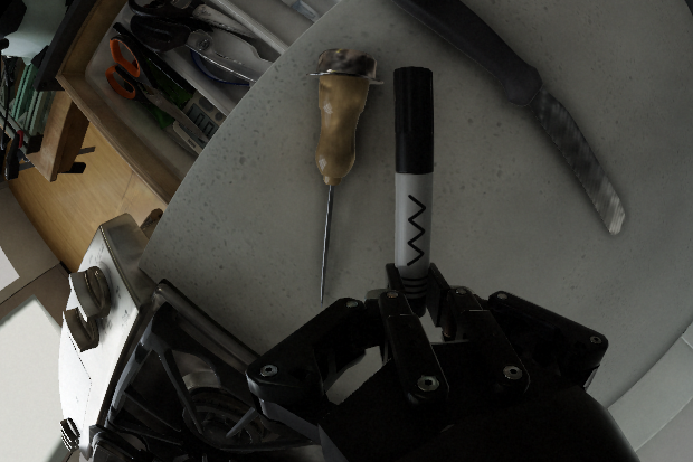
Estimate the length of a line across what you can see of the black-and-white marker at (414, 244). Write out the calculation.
Physical span ≈ 1.9 cm
Edge pixels: (394, 244), (431, 245)
Apparent span = √((431 - 394)² + (245 - 244)²) = 37 px
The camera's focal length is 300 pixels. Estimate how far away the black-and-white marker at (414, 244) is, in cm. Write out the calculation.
Depth = focal length · physical span / apparent span = 300 · 1.9 / 37 = 15.4 cm
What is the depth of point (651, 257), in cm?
22.3
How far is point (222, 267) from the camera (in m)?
0.225
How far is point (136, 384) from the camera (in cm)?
28.3
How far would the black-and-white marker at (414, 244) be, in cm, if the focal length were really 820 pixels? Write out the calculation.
Depth = focal length · physical span / apparent span = 820 · 1.9 / 37 = 42.1 cm
